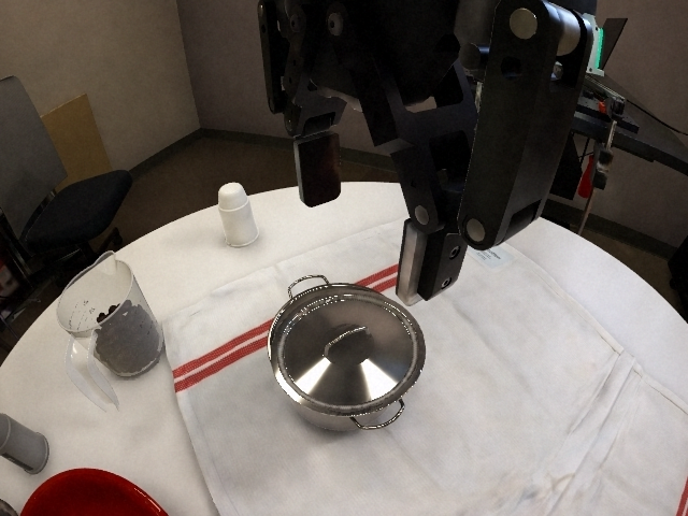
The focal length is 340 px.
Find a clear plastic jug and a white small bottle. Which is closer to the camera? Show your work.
Clear plastic jug: pixel (129, 356), depth ≈ 24.3 cm
White small bottle: pixel (235, 203), depth ≈ 36.2 cm
Depths: 24.3 < 36.2
Answer: clear plastic jug
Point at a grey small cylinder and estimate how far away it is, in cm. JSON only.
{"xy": [15, 441], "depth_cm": 16.0}
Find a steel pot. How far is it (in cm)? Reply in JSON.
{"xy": [311, 291], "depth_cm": 25.1}
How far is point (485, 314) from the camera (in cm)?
31.2
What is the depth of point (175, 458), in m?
0.214
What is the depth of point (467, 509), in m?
0.183
